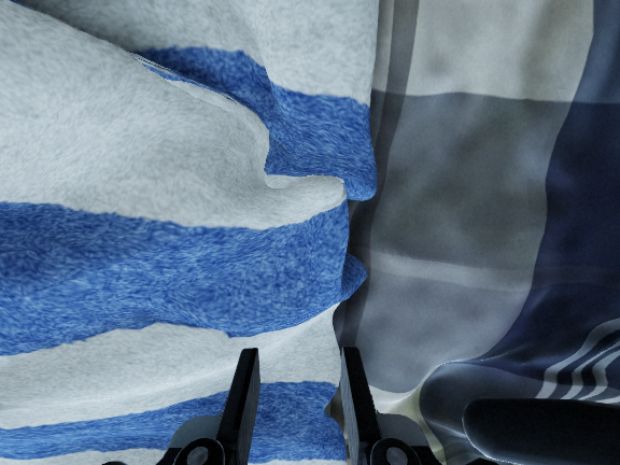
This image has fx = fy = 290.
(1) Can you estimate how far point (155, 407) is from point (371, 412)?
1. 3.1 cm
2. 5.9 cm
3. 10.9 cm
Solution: 3
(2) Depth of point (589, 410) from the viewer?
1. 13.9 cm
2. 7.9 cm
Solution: 1
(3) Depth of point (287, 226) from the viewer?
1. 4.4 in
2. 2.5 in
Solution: 1
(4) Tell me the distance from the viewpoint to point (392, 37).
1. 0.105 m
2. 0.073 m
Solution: 1
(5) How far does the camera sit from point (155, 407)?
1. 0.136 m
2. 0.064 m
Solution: 1
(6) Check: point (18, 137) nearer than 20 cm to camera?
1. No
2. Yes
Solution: 2
